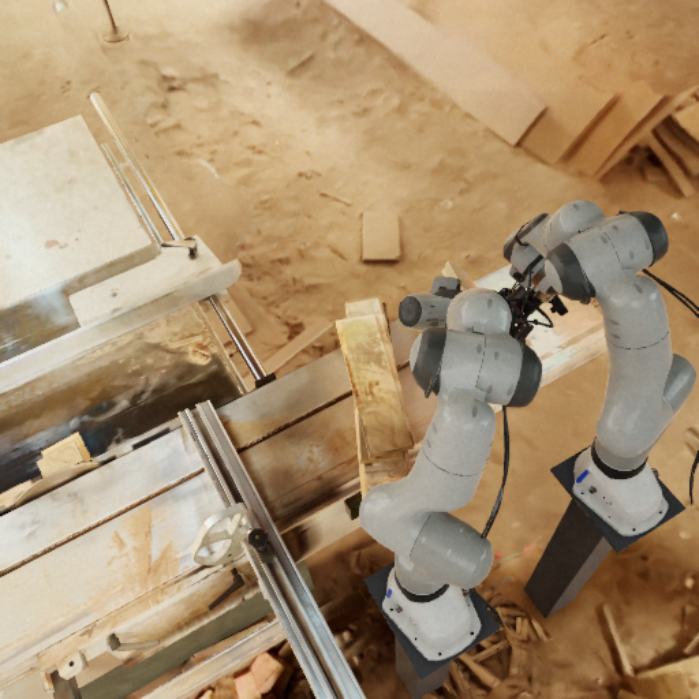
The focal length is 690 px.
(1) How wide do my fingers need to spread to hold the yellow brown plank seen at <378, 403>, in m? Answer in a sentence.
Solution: The real width of the yellow brown plank seen at <378, 403> is roughly 0.10 m.
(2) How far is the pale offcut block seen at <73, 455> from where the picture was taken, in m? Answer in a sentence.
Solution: Looking through the camera, the pale offcut block seen at <73, 455> is about 1.72 m away.
